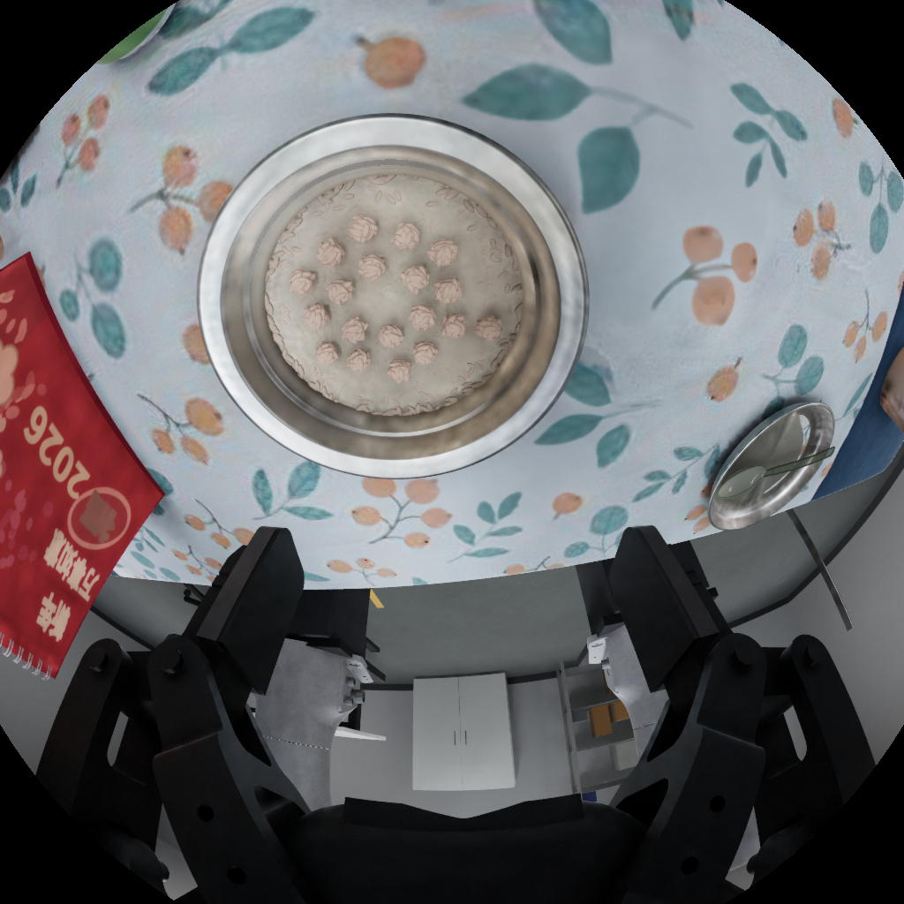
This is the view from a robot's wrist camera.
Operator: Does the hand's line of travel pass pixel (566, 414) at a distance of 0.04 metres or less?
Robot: nope
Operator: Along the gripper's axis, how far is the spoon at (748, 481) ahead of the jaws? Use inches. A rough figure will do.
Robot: 4 inches forward.
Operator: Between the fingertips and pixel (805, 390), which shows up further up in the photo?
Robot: In the photo, pixel (805, 390) appears further up.
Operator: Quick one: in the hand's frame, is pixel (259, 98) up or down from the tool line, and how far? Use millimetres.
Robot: The gripper's vertical error to pixel (259, 98), expressed in its own frame, is 148 millimetres up.
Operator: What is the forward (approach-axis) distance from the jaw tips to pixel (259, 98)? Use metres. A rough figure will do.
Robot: Approx. 0.06 metres.
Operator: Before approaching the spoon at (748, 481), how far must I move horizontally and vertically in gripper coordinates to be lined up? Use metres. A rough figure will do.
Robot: It's 0.23 metres right and 0.06 metres down in the gripper's frame.
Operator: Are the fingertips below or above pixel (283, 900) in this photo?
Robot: The fingertips appear above pixel (283, 900) in the photo.
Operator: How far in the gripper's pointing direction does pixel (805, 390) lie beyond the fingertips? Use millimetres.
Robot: 97 millimetres ahead.
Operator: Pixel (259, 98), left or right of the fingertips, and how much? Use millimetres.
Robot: Best guess: 74 millimetres left.
